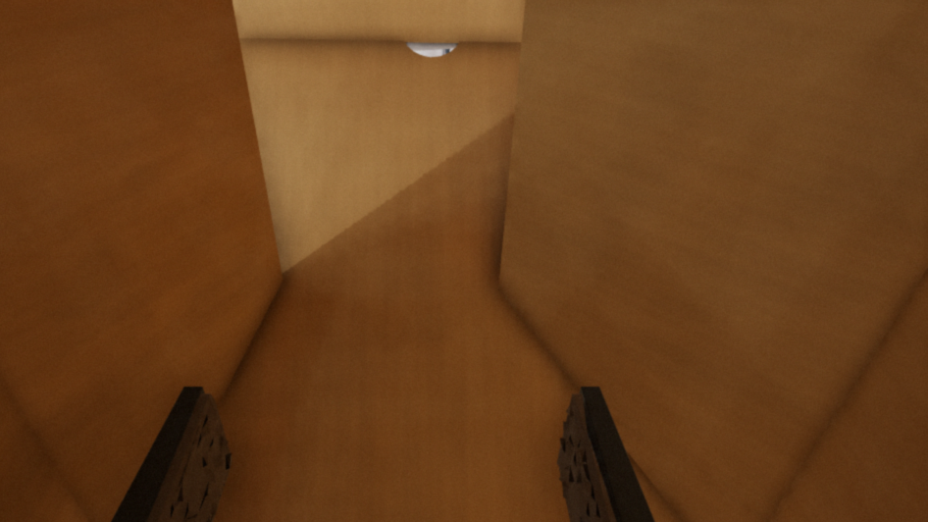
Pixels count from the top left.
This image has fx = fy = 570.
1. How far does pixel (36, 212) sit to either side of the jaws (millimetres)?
left by 69 mm
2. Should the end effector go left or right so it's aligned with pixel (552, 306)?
right
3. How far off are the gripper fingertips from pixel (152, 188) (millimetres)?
around 79 mm
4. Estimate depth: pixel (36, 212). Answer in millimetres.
around 113 mm
